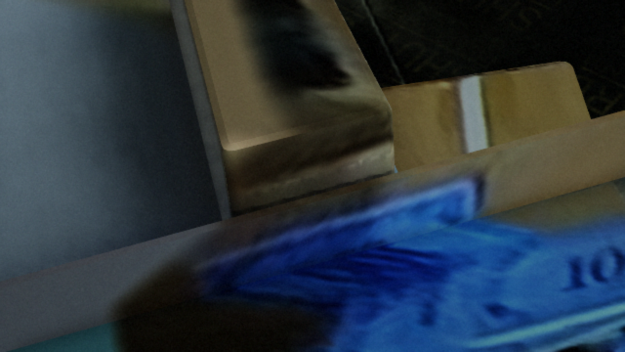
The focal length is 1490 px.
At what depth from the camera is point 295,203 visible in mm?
440

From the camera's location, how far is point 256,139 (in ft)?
1.407

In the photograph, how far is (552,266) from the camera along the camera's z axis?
45.2cm

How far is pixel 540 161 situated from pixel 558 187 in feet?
0.050

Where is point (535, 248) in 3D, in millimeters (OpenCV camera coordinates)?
(68, 22, 457)

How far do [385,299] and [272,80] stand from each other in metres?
0.074

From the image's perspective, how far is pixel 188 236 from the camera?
433mm

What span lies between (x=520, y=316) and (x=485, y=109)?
1.432ft

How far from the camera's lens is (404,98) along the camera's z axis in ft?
2.894

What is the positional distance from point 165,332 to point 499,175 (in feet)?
0.368

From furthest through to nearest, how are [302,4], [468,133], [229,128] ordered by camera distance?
1. [468,133]
2. [302,4]
3. [229,128]

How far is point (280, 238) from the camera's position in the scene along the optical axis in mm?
446

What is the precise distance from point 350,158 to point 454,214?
43mm

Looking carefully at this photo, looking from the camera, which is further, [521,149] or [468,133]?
[468,133]

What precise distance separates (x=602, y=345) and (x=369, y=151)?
3.46 inches

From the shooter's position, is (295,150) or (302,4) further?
(302,4)

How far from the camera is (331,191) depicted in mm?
443

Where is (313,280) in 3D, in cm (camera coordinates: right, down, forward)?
(0.0, 3.2, 45.4)

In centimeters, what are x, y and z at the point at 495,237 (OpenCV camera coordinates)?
(5.7, 1.9, 46.2)

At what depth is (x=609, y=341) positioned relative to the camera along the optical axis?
1.412 ft

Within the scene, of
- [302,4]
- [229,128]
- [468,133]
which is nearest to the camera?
[229,128]

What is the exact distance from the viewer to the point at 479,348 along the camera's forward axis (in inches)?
16.99

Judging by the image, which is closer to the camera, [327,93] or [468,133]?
[327,93]
